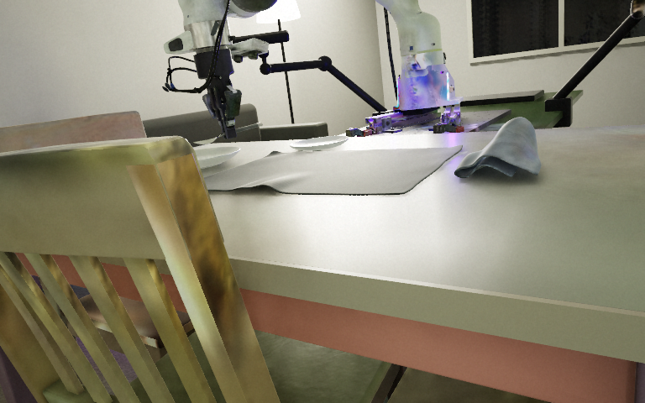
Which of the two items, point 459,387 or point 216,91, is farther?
point 216,91

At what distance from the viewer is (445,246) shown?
1.351 ft

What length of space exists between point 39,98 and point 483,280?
2.723 metres

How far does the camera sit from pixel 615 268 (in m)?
0.333

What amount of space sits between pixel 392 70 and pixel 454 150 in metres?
0.727

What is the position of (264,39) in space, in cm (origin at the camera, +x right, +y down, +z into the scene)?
(-17.9, -49.6, 144.9)

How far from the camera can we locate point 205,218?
373 mm

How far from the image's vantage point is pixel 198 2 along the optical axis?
0.893m

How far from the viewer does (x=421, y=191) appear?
604mm

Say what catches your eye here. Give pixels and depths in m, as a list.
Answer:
- large white plate (213, 153): 1.121 m
- dark rectangular slab (509, 99): 1.805 m
- small white empty plate (303, 143): 1.136 m
- blue cloth napkin (510, 148): 0.596 m

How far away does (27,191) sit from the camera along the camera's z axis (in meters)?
0.380

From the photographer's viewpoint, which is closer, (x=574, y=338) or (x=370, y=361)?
(x=574, y=338)

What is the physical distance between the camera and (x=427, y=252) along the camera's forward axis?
40.4cm

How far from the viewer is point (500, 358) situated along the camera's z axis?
1.201 feet

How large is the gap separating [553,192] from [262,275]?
1.100ft

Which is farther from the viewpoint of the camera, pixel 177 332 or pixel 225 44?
pixel 225 44

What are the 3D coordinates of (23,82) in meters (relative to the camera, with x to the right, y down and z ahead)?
(-1.519, -0.603, 2.397)

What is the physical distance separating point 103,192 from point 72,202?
0.120 feet
